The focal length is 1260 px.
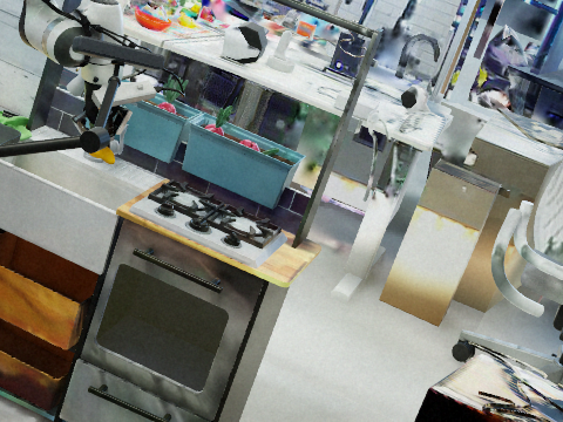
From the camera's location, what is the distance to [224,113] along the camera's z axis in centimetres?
281.8

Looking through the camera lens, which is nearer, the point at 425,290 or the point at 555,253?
the point at 555,253

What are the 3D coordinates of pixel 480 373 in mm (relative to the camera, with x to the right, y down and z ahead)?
(428, 350, 2725)

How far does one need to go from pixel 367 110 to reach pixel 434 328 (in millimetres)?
771

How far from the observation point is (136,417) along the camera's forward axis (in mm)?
2795

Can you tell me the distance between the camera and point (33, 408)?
2877mm

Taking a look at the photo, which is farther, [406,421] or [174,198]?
[406,421]

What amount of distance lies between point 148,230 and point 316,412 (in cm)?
91.7

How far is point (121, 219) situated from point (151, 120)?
28.7 centimetres

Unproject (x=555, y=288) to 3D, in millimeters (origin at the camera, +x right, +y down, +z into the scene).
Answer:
(774, 220, 3581)

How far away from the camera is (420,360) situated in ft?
12.686

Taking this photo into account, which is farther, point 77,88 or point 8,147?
point 77,88

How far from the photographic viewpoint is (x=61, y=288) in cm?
304.2

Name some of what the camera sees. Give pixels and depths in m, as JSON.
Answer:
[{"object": "oven door", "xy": [191, 322], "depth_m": 2.716}, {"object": "teal planter", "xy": [232, 175], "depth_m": 2.837}, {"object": "red radish", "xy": [221, 118], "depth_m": 2.829}]

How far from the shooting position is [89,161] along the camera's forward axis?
2870 mm

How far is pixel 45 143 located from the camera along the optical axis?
2163 millimetres

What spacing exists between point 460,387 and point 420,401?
100.1 centimetres

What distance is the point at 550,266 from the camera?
11.371ft
